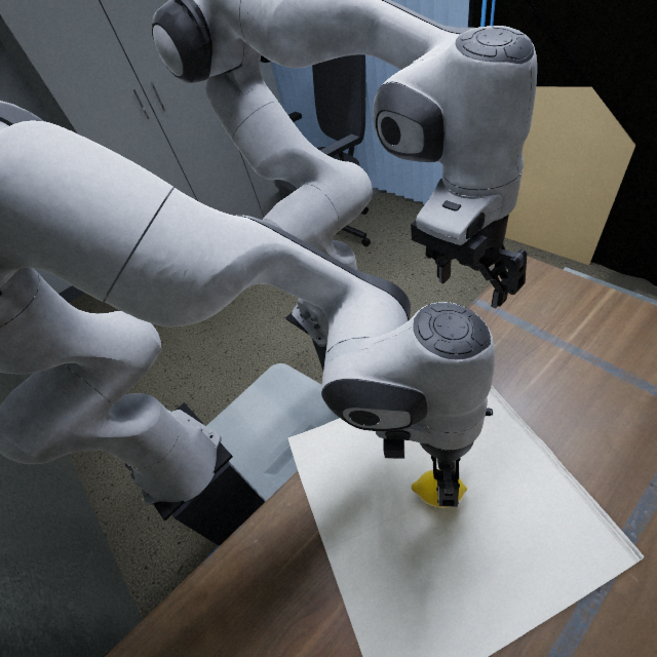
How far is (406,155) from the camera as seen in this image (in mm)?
461

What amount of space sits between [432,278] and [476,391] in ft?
6.501

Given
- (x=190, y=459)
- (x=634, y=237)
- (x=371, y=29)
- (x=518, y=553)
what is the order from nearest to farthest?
(x=371, y=29)
(x=518, y=553)
(x=190, y=459)
(x=634, y=237)

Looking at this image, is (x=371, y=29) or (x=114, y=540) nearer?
(x=371, y=29)

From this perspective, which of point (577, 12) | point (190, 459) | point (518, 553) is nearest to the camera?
point (518, 553)

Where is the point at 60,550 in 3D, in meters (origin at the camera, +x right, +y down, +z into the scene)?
(-0.878, 0.727, 1.304)

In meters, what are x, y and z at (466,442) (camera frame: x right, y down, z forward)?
(0.160, 0.133, 0.461)

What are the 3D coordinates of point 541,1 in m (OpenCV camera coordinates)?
(0.847, -1.299, 1.584)

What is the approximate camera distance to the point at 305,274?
1.408 ft

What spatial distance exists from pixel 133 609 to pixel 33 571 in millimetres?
483

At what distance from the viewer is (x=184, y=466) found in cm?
75.4

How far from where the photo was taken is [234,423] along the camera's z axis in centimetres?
145.5

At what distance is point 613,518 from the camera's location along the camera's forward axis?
25.22 inches

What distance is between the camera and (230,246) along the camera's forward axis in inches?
12.88

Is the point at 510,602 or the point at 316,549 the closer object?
the point at 510,602

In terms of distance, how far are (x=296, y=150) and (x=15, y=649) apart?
4.006 feet

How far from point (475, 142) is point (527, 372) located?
1.913ft

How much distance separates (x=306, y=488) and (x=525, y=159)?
1.982 metres

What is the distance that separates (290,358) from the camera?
82.47 inches

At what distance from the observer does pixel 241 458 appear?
1.363 metres

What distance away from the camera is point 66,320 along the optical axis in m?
0.486

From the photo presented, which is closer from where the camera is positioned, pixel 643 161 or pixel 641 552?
pixel 641 552

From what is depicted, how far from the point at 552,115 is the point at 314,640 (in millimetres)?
2120
